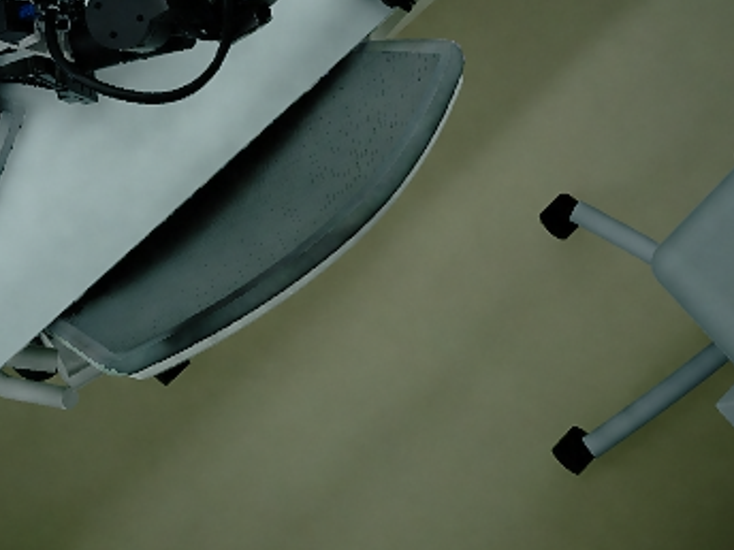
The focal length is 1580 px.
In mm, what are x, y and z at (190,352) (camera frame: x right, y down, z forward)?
(-147, 65, 1320)

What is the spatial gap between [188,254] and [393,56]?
26.5cm

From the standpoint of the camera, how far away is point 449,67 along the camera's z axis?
1393 millimetres

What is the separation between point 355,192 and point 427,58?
0.149 metres

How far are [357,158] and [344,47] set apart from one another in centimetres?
16.6

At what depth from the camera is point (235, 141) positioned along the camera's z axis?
148.3 centimetres

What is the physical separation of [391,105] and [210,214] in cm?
20.5

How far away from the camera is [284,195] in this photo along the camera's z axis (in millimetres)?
1431

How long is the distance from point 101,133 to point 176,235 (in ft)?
0.395

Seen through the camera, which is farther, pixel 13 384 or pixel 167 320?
pixel 13 384

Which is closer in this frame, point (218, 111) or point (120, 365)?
point (120, 365)

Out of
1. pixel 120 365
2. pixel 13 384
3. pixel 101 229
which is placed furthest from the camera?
pixel 13 384

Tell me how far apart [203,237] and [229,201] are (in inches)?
2.11

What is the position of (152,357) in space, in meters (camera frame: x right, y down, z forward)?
(-0.176, 0.067, 1.298)

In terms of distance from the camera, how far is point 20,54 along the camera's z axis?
144.4cm

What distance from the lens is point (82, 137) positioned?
1447 mm

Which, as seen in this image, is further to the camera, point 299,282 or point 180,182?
point 180,182

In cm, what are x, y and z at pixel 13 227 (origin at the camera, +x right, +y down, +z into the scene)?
(-31.8, -4.3, 141.9)

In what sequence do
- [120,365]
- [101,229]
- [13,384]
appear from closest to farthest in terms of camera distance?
[120,365], [101,229], [13,384]

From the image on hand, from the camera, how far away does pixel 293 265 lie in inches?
52.49

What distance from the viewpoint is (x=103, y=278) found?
1.489 meters

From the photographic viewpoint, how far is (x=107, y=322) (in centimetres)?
137.5

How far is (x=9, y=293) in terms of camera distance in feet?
4.625
